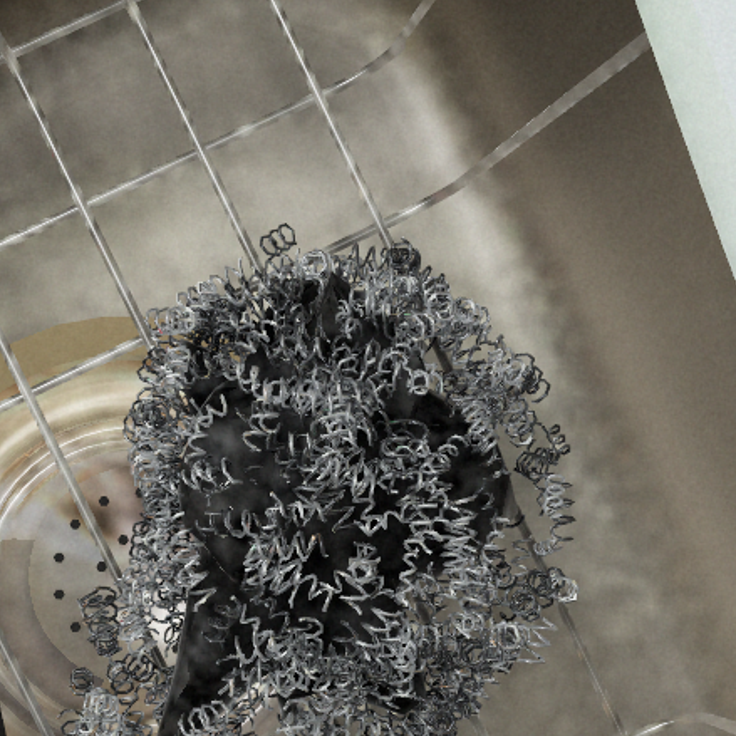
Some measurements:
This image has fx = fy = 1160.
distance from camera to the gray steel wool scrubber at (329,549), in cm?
18.7 centimeters.
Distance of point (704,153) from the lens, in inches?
3.5 inches.
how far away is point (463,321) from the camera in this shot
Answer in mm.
194 millimeters.
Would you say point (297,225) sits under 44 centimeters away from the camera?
Yes.
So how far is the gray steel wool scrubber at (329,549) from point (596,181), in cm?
9.5 centimeters.
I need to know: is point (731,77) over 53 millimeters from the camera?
Yes.
